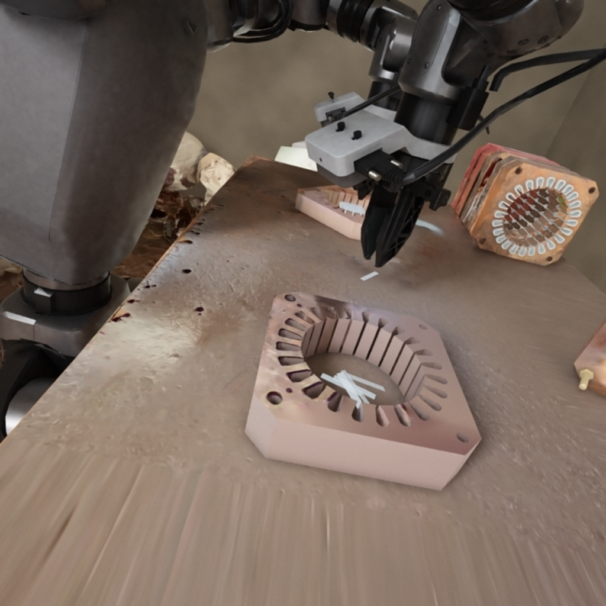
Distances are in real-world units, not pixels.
How far off is point [492, 213] from point [442, 453]? Roughly is fine.
0.46 m
Identify the one closer to the camera: point [406, 181] or point [442, 453].
Point [442, 453]
What is the direct line distance between the empty stator core at [424, 437] and point [406, 181]? Roughly is fine.
0.15 m
Is the empty stator core at [424, 437] more distant from the camera than 0.4 m?
No
From the camera, how far is point [49, 33]? Roughly is fine.
0.25 m
Not the pixel distance, the real one: how far is point [353, 97] from point [470, 94]? Roughly is fine.
0.24 m
If you stretched a string from point [49, 33] straight to point [42, 248], how long would it be? Roughly is fine.
0.17 m
Find the depth of point [492, 213]. Roughly is fine.
0.57 m
